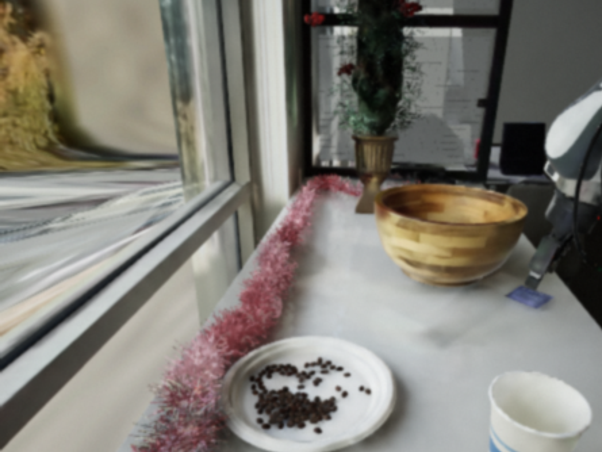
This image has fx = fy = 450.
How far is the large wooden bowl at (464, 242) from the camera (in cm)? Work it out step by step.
Actual size ≈ 25.9 cm
Edge pixels: (378, 235), (520, 235)
Size in pixels = 520 - 378 = 142 px
Depth = focal length · actual size / size in pixels = 450 · 25.9 / 142 = 82.1 cm
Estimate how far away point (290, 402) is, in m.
0.564
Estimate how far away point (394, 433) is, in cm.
53.0
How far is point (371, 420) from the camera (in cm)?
51.6
